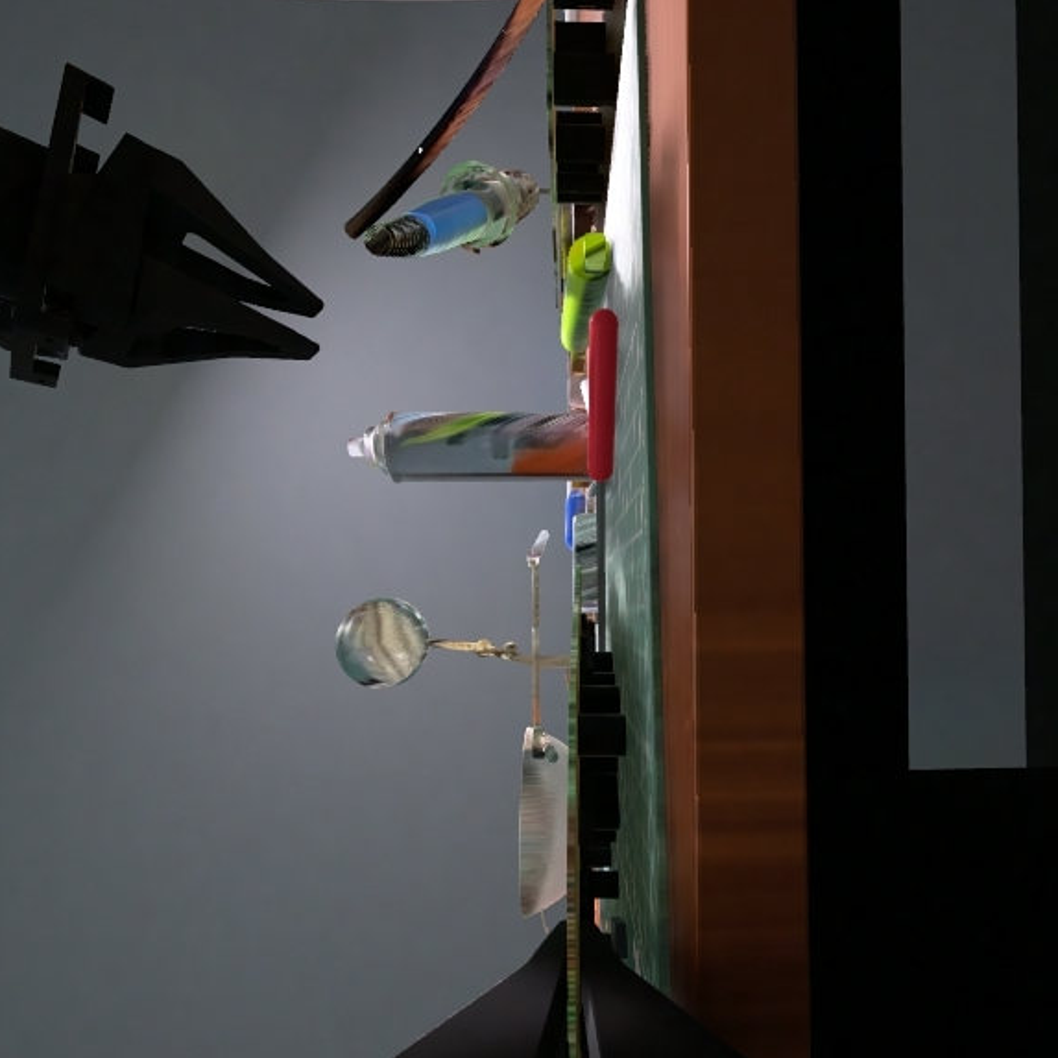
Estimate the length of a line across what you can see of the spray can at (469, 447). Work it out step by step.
True size ≈ 4.5 cm
Edges: (469, 411), (470, 481)
Size in the image = sqrt((470 - 469)^2 + (481 - 411)^2) = 70 px
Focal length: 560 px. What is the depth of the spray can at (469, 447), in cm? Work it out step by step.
Depth = focal length * true size / size in the image = 560 * 4.5 / 70 = 36.0 cm
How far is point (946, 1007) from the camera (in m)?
0.353
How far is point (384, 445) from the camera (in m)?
0.349
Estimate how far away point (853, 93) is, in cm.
68.9
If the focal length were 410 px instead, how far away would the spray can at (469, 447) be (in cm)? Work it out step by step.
Depth = focal length * true size / size in the image = 410 * 4.5 / 70 = 26.4 cm
